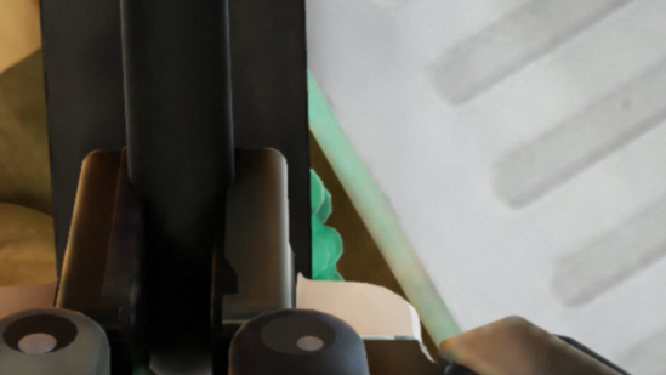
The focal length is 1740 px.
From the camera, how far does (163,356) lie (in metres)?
0.19

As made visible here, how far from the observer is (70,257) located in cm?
16.8

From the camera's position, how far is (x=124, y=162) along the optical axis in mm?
186

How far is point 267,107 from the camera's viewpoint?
231 millimetres

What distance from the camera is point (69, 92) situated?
22.7cm

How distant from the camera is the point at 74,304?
16.0 cm

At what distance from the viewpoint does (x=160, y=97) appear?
6.99 inches

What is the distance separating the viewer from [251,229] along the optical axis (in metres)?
0.17

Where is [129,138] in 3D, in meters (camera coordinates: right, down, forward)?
(-0.021, -0.005, 0.181)

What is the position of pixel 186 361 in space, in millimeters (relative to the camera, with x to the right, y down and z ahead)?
(-16, 19, 192)

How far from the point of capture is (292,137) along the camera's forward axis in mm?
232
